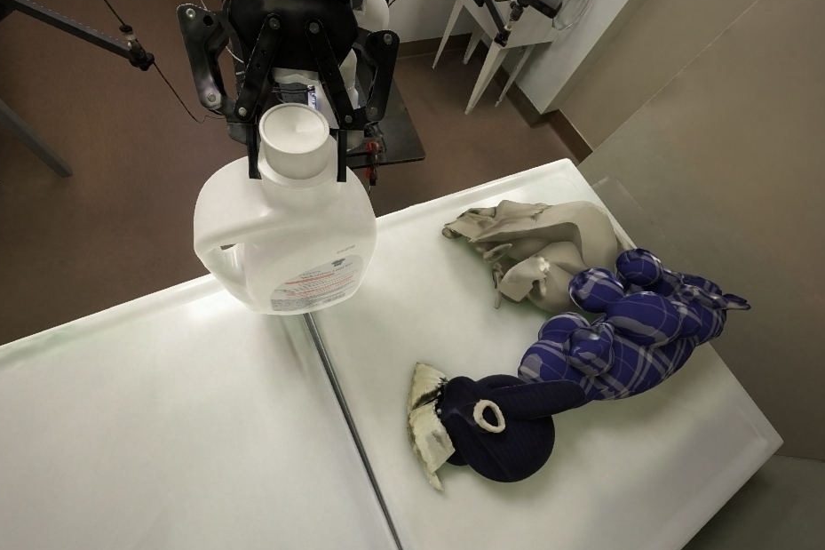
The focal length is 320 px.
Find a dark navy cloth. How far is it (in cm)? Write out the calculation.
Location: (497, 412)
Edges: (406, 424), (554, 441)
Size in pixels = √((554 - 406)² + (441 - 424)²) = 149 px
Physical size ≈ 19.5 cm
Depth = focal length × physical size / size in pixels = 320 × 19.5 / 149 = 41.9 cm
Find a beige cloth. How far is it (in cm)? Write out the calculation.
Location: (547, 255)
Edges: (537, 306), (538, 203)
Size in pixels = √((538 - 537)² + (306 - 203)²) = 103 px
Physical size ≈ 18.1 cm
Depth = focal length × physical size / size in pixels = 320 × 18.1 / 103 = 56.2 cm
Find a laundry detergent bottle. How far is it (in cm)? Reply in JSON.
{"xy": [305, 227], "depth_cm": 26.7}
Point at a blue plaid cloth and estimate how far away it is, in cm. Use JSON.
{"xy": [636, 308], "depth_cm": 44.9}
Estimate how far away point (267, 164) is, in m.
0.231
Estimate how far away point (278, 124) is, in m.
0.218
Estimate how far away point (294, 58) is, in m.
0.217
